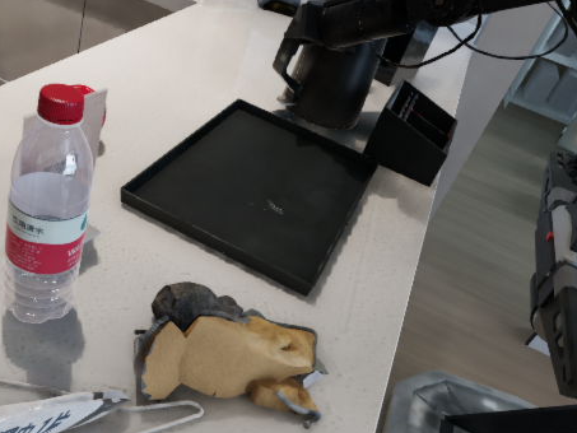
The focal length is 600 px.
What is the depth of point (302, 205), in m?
0.768
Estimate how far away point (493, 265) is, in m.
2.422
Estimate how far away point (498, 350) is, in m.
2.003
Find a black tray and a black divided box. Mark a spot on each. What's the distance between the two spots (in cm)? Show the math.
Black tray: pixel (247, 204), depth ~ 73.8 cm
Black divided box: pixel (403, 136), depth ~ 89.2 cm
Difference across the image ~ 26.1 cm
Depth difference = 89.2 - 73.8 = 15.4 cm
Total distance = sqrt(difference across the image**2 + depth difference**2) = sqrt(26.1**2 + 15.4**2) = 30.3 cm
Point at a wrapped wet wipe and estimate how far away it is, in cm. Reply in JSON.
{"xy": [22, 419], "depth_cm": 41.1}
